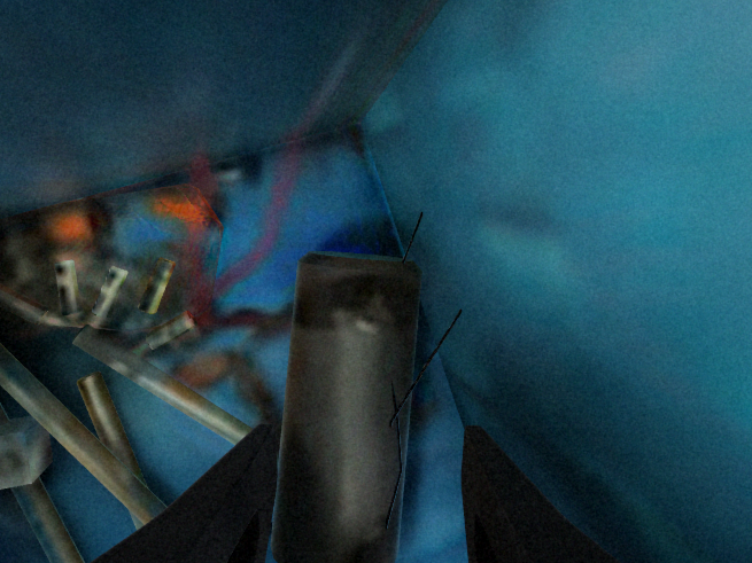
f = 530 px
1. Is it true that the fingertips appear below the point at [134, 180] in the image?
Yes.
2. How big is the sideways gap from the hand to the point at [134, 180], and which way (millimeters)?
54 mm to the left or so.
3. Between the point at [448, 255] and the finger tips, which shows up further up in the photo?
In the photo, the point at [448, 255] appears further up.
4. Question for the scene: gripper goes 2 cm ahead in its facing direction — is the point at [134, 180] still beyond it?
yes
